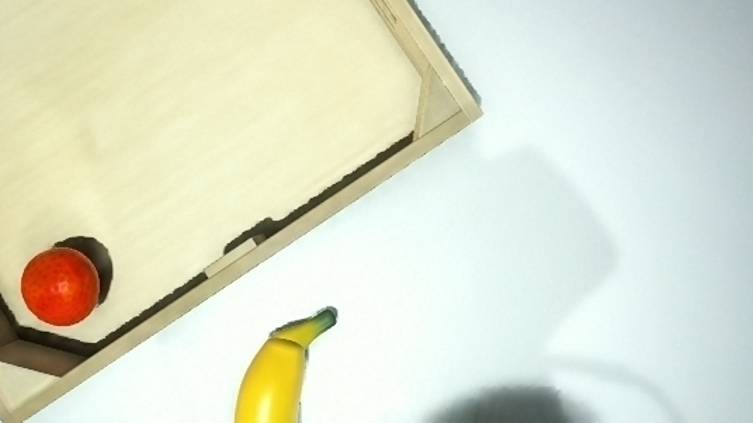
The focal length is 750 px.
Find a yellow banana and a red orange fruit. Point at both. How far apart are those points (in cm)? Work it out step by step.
Yellow banana: at (273, 384), depth ~ 41.0 cm
Red orange fruit: at (68, 277), depth ~ 40.4 cm
Offset in the image plane ~ 12.4 cm
Depth offset = 41.0 - 40.4 = 0.6 cm
Straight-line distance = sqrt(offset in the image plane**2 + depth offset**2) = sqrt(12.4**2 + 0.6**2) = 12.4 cm
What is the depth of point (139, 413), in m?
0.446
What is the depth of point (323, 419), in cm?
44.1
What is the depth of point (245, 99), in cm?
44.6
